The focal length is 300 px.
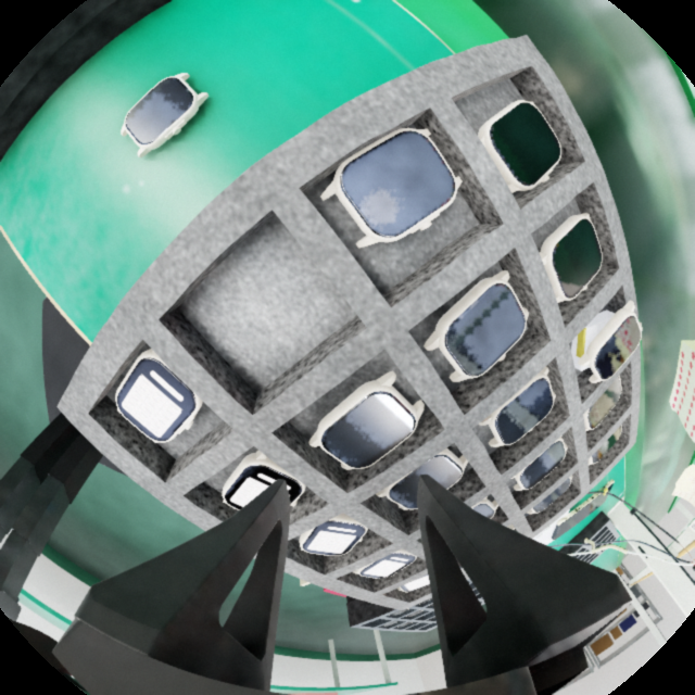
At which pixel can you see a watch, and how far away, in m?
(611, 358), 0.139 m

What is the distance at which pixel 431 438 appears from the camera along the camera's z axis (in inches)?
5.54

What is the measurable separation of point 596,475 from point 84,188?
1.624 ft

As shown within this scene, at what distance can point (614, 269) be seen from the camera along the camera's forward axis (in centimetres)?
12.6

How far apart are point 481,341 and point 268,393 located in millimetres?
102

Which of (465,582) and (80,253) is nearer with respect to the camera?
(465,582)

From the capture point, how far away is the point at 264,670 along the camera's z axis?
4.7 centimetres

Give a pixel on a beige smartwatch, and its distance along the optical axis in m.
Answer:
(377, 426), 0.141 m

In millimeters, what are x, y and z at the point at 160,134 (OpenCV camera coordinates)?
(-109, -125, 119)

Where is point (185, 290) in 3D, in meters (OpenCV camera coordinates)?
(-0.061, -0.021, 0.099)

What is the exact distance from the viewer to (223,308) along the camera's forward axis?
0.405 ft

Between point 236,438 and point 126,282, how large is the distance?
133mm

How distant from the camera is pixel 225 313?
4.89 inches

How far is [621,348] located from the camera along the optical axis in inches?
5.30

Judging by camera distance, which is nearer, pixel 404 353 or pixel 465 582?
pixel 465 582

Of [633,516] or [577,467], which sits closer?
[577,467]

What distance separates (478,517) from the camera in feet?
0.194

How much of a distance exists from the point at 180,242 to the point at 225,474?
130 mm

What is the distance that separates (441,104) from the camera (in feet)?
0.281
